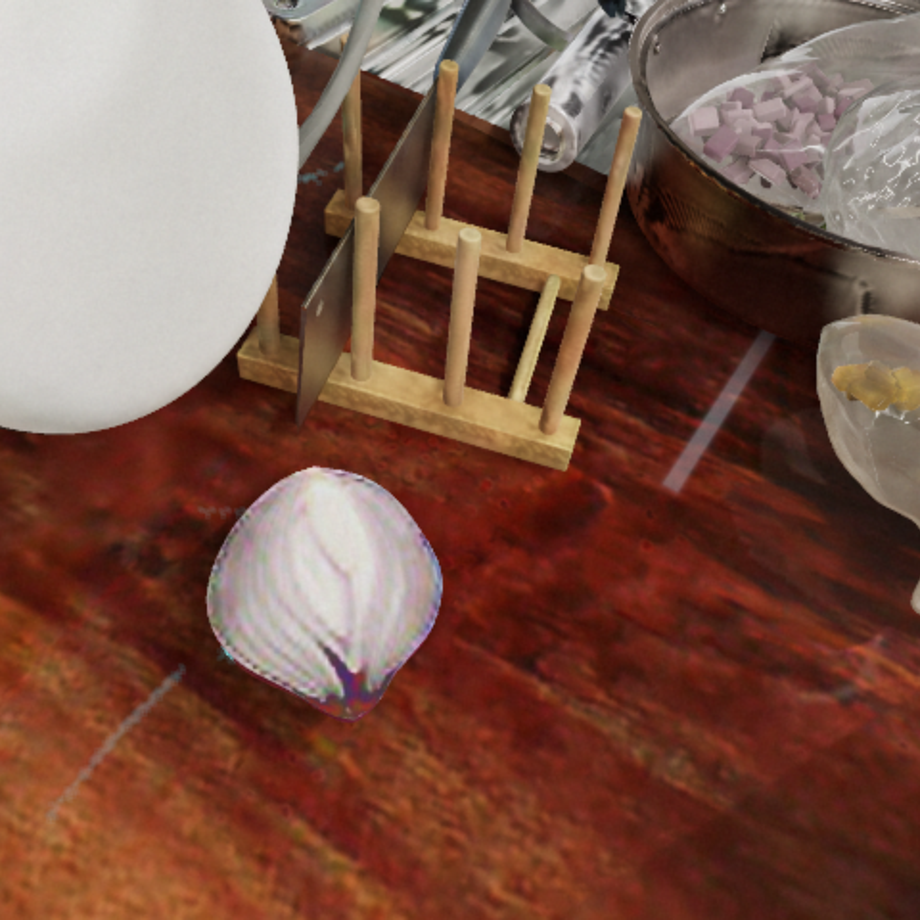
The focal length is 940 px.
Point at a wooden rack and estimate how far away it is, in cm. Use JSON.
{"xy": [518, 434], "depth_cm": 41.4}
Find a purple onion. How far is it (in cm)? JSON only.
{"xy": [280, 591], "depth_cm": 32.7}
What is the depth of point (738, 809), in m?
0.341
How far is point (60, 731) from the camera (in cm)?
32.7
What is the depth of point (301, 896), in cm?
30.5
